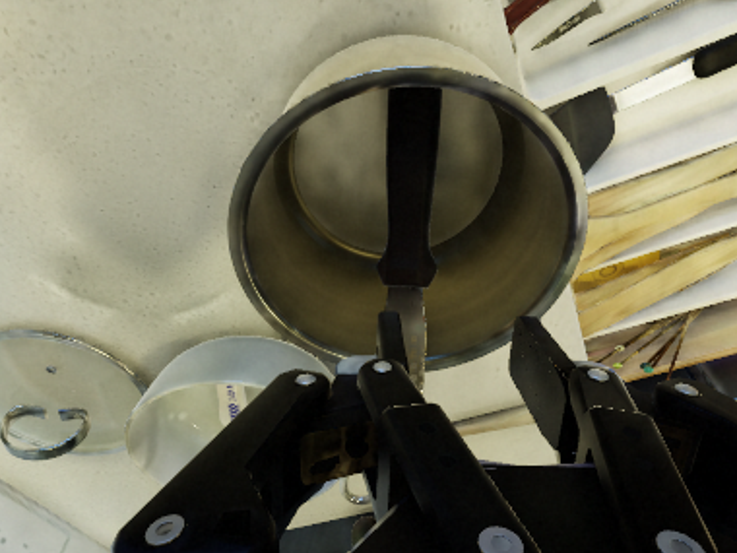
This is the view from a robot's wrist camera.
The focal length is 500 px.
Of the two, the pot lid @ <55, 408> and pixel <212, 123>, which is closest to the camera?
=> pixel <212, 123>
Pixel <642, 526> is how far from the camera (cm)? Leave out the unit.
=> 7.3
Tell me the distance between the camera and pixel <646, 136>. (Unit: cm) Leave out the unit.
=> 48.1
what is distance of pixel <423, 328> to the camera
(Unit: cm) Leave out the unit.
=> 29.1
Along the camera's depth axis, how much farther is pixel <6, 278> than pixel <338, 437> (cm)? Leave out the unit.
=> 27.2
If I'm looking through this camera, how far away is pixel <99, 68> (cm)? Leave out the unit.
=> 29.7
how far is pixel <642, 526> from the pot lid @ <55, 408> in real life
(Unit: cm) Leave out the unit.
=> 49.5
